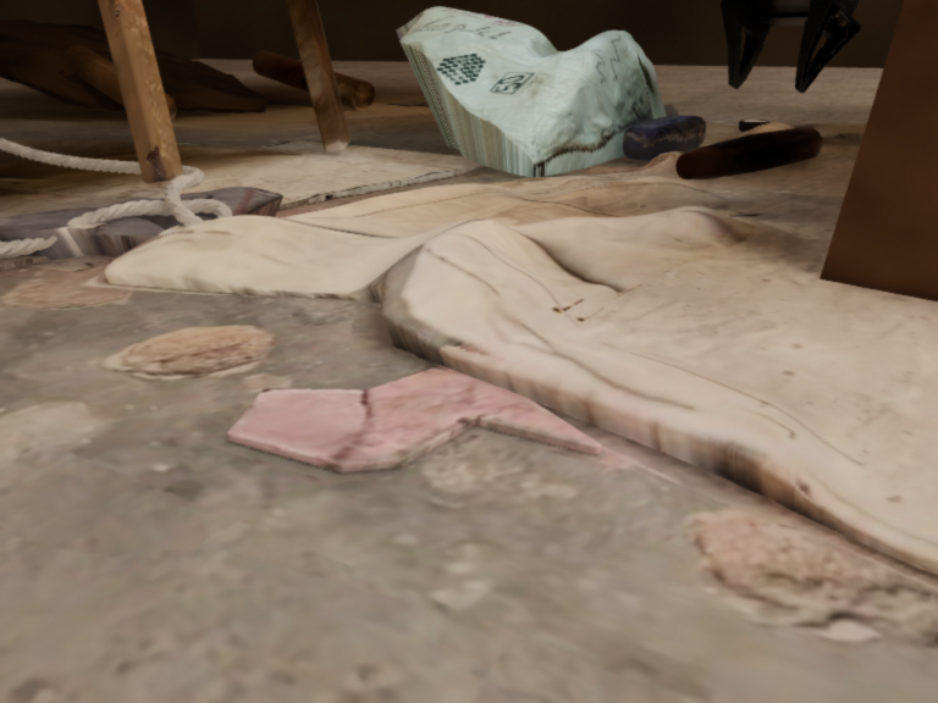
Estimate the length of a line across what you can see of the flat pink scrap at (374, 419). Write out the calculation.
Real span ~ 12.6 cm
Edge pixels: (229, 430), (544, 408)
Span in the image = sqrt((544 - 229)**2 + (430 - 408)**2) = 316 px
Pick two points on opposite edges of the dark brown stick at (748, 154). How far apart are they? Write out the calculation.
Real span ~ 3.6 cm
Edge pixels: (745, 135), (751, 171)
Span in the image = sqrt((751 - 745)**2 + (171 - 135)**2) = 36 px
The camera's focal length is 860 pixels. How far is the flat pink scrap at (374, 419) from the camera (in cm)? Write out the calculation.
Depth = focal length * real span / span in the image = 860 * 12.6 / 316 = 34.3 cm
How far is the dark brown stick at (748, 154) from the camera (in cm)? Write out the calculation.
Depth = focal length * real span / span in the image = 860 * 3.6 / 36 = 86.0 cm
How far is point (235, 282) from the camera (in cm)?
51.6
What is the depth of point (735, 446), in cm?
29.4
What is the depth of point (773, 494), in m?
0.289
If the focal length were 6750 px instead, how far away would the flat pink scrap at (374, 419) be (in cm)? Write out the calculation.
Depth = focal length * real span / span in the image = 6750 * 12.6 / 316 = 269.1 cm
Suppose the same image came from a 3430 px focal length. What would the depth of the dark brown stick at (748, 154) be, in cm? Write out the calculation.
Depth = focal length * real span / span in the image = 3430 * 3.6 / 36 = 343.0 cm
